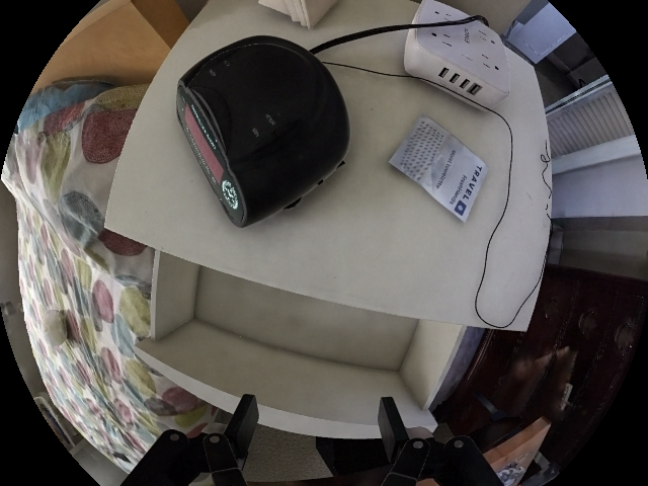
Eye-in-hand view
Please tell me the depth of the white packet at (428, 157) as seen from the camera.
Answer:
15.1 cm
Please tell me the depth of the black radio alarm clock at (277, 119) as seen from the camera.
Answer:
10.6 cm
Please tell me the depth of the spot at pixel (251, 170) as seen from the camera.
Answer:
10.9 cm
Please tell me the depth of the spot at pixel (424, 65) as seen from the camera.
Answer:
13.0 cm
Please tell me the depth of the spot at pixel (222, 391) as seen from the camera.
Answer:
20.3 cm
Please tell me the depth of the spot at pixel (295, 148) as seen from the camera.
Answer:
11.2 cm
